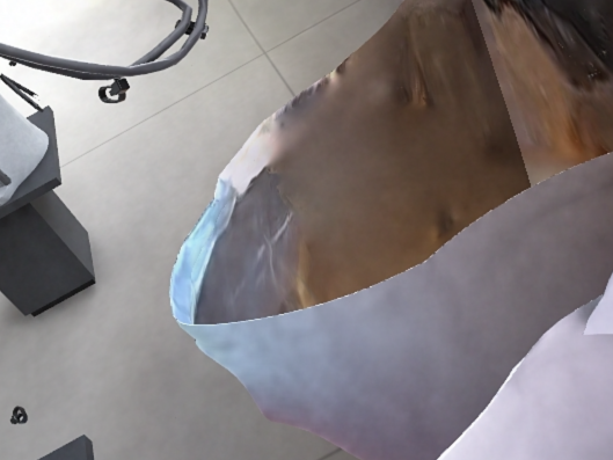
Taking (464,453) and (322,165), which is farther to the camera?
(322,165)

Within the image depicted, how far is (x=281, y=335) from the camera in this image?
41.4cm

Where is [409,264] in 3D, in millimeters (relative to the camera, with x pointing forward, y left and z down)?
(704, -91, 31)

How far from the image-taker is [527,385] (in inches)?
12.16

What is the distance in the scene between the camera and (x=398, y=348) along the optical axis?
41.3 centimetres

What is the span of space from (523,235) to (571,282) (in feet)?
0.133

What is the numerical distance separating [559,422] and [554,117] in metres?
0.383

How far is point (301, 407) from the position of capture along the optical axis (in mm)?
456

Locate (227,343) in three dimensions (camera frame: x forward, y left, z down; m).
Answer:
(0.432, 0.043, 0.062)

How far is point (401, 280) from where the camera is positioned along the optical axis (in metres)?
0.390

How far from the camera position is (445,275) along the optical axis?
39.2 centimetres

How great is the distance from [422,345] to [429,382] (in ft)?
0.085

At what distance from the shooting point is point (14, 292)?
1.099 m

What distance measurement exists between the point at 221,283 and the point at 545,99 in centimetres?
31.4

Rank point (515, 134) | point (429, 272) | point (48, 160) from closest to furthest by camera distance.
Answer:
point (429, 272) → point (515, 134) → point (48, 160)

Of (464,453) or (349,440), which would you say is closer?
(464,453)

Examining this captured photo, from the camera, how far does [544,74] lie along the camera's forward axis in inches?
24.88

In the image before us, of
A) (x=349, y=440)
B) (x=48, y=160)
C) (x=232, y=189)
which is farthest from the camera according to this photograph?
(x=48, y=160)

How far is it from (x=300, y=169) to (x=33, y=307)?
678mm

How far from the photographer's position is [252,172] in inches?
21.28

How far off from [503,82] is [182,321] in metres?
0.345

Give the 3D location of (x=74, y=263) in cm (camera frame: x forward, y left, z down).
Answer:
(110.2, 32.1, 4.7)

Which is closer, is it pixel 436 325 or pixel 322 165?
pixel 436 325
